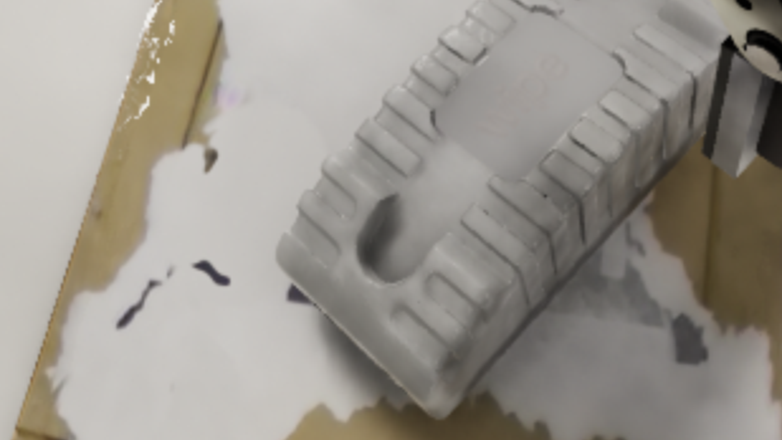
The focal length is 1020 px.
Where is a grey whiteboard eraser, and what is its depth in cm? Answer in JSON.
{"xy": [504, 175], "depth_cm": 23.8}
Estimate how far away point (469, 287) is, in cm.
22.9
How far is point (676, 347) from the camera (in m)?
0.263
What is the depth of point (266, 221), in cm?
30.3
